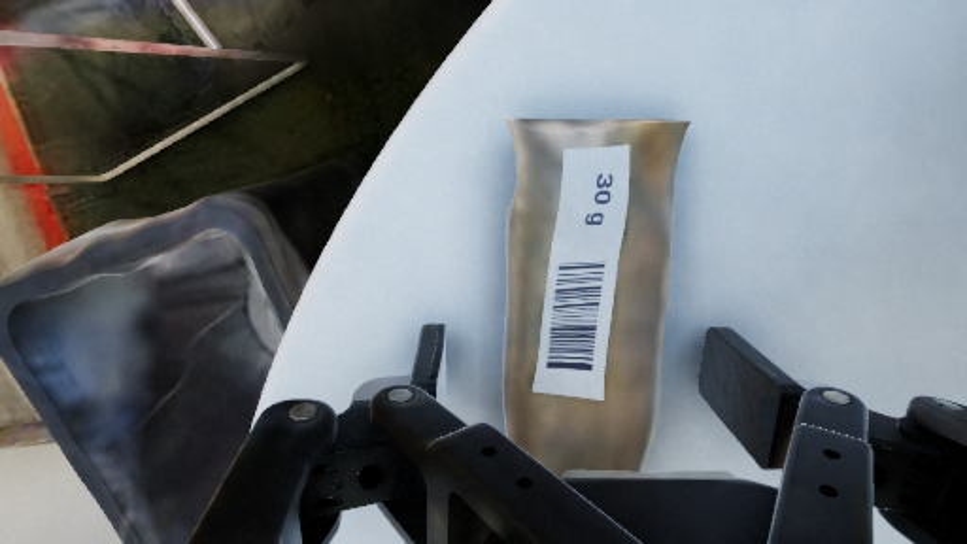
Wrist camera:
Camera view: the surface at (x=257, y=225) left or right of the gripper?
Left.
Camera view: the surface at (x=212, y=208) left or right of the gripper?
Left.
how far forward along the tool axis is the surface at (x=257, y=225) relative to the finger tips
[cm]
Approx. 28.4 centimeters.
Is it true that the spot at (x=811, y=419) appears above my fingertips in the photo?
No.
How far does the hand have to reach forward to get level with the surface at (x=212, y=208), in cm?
Approx. 28.1 centimeters.
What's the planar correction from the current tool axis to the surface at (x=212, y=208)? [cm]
23.1 centimeters left, 2.0 centimeters down.
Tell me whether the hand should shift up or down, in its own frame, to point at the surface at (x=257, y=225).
Down.
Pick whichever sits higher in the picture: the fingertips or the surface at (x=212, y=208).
The surface at (x=212, y=208).
